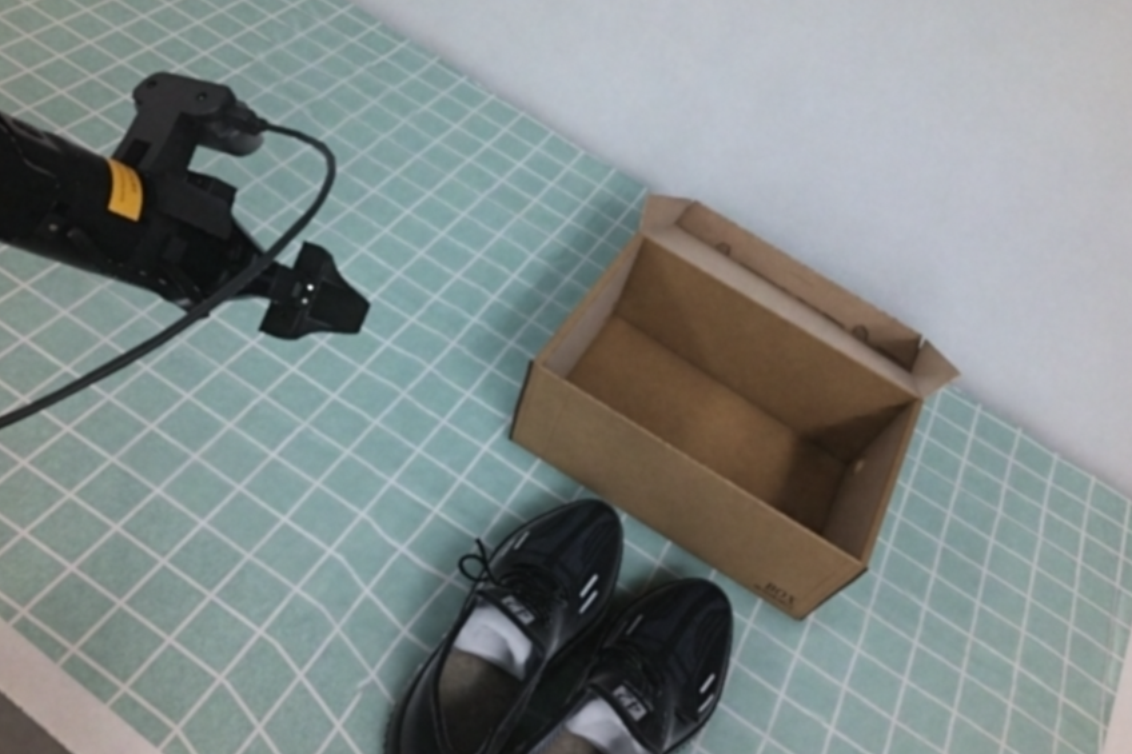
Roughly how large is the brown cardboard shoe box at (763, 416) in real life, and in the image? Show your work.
Actual size ≈ 32.2 cm
Opposite edges: (580, 301), (891, 497)
Apparent size = √((891 - 580)² + (497 - 301)²) = 368 px
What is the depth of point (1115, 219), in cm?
84.7
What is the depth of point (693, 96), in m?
1.019
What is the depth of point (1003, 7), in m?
0.793
